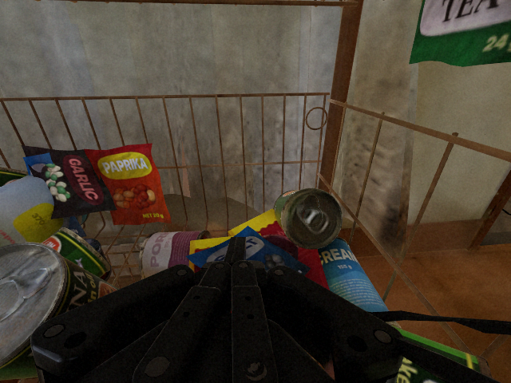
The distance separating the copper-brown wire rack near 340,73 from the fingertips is 22.1 cm.
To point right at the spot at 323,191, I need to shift 7.1 cm right and 3.5 cm up.
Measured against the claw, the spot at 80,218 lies left.
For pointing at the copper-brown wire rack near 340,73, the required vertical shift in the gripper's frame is up.
